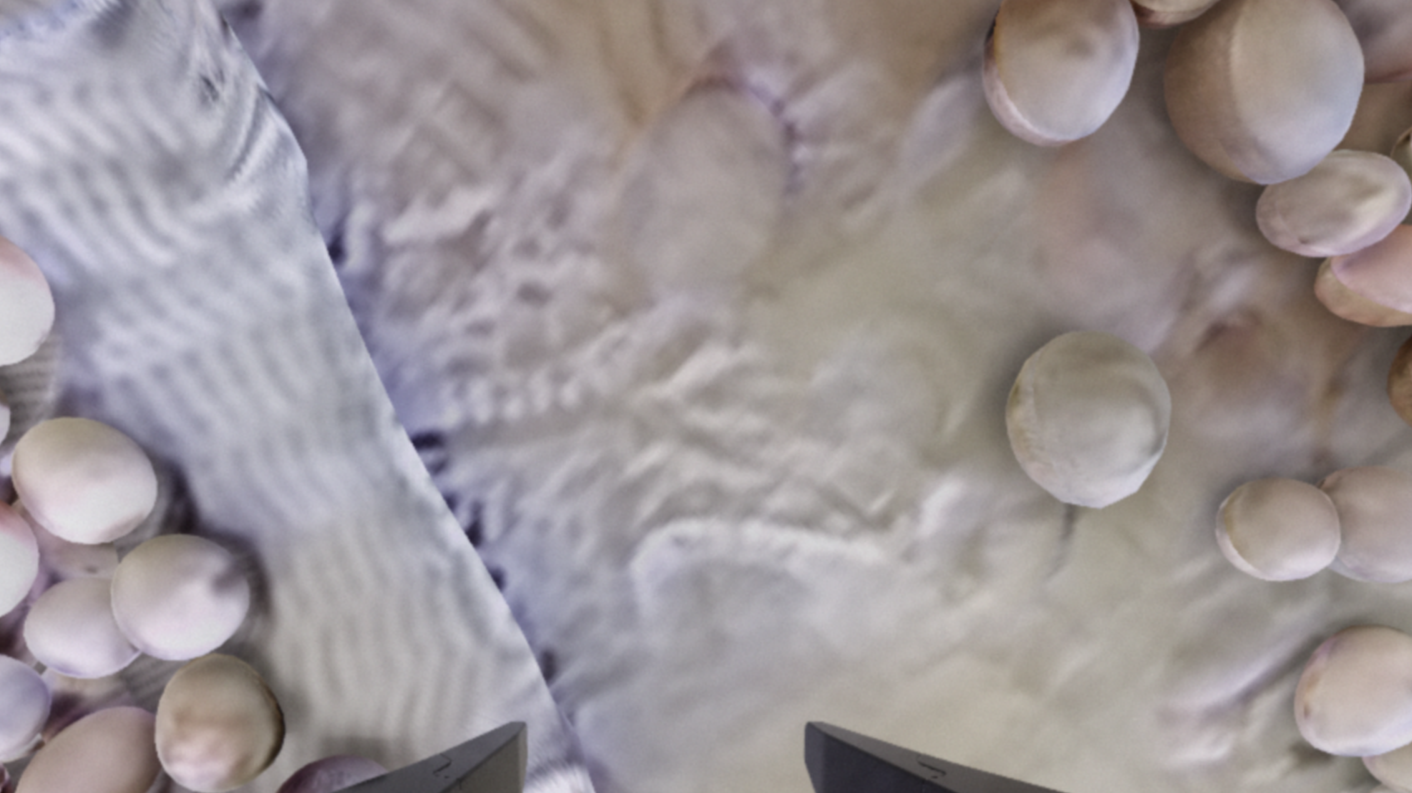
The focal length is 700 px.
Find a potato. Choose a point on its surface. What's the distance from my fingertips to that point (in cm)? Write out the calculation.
Where the fingertips would meet: pixel (665, 737), depth ~ 16.8 cm
Potato: pixel (1344, 676), depth ~ 24.8 cm
Ahead = object depth - fingertip depth = 24.8 - 16.8 = 8.0 cm
Right of the fingertips ~ 24.9 cm
Down from the fingertips ~ 1.3 cm
Distance = sqrt(ahead**2 + right**2 + down**2) = sqrt(8.0**2 + 24.9**2 + 1.3**2) = 26.2 cm
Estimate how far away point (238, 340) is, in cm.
20.5
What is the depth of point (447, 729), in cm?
23.6
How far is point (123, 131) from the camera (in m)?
0.21
